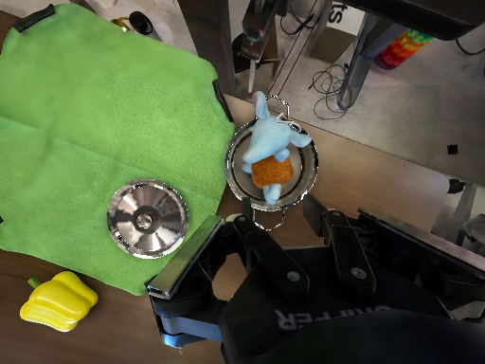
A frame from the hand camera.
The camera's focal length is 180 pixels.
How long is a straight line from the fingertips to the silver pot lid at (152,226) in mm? around 150 mm
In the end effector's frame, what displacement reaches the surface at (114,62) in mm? left by 176 mm, up by 137 mm, forward by 91 mm
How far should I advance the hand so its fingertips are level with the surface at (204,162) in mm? around 61 mm
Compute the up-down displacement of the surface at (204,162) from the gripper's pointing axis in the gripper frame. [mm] up by 26 mm
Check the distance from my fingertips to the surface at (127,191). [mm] around 175 mm
